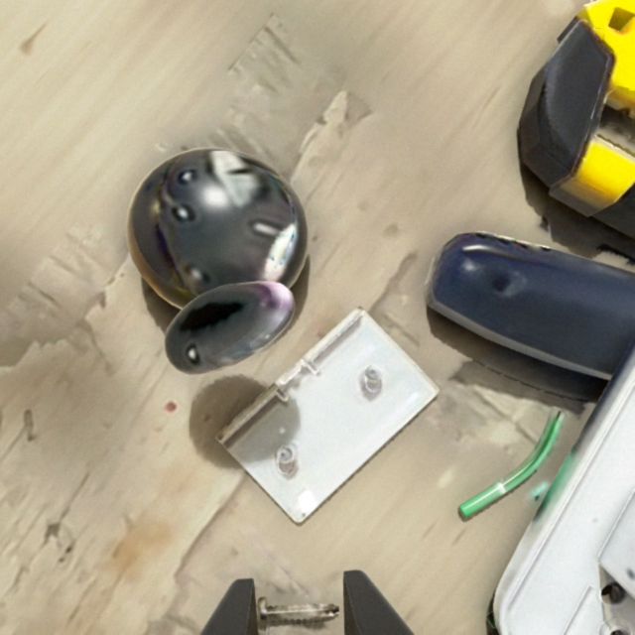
Question: What depth does the camera see the screw near column 277, row 613 at?
A) 138 mm
B) 239 mm
Answer: A

Question: What depth would a depth sensor at the camera report for the dark blue tool handle near column 544, row 315?
A) 76 mm
B) 136 mm
C) 243 mm
D) 42 mm
Answer: B

Question: Has the green wire near column 555, row 423 got more than 300 mm of space between it and the camera?
A) No
B) Yes
Answer: A

Question: Checking: how far is point column 215, row 127 from my camera right now?
A) 572 mm
B) 78 mm
C) 295 mm
D) 152 mm
Answer: D

Question: What's the camera's distance to the shiny dark rounded knob near column 190, row 209?
A) 226 mm
B) 126 mm
Answer: B

